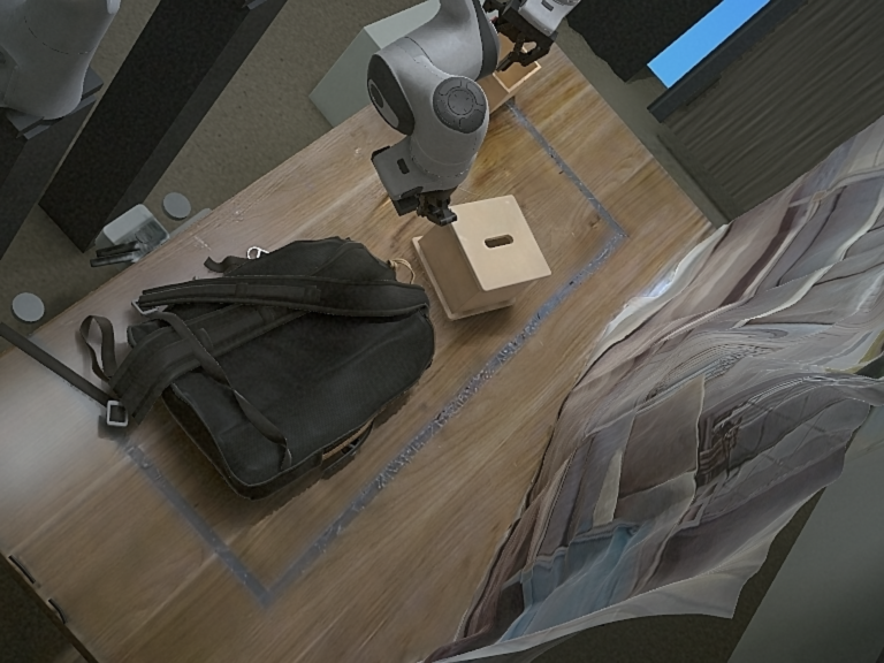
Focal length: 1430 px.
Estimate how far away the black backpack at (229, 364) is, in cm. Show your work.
Real size ≈ 32.3 cm
Edge pixels: (202, 278), (270, 495)
Size in the image = sqrt((270 - 202)^2 + (495 - 278)^2) = 227 px
Distance = focal length * real size / size in the image = 1430 * 32.3 / 227 = 203.5 cm
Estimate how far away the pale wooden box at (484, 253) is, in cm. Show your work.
Real size ≈ 18.5 cm
Edge pixels: (428, 280), (531, 231)
Size in the image = sqrt((531 - 428)^2 + (280 - 231)^2) = 114 px
Distance = focal length * real size / size in the image = 1430 * 18.5 / 114 = 232.1 cm
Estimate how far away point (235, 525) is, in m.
1.937
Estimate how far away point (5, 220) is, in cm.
231.1
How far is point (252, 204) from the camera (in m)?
2.189
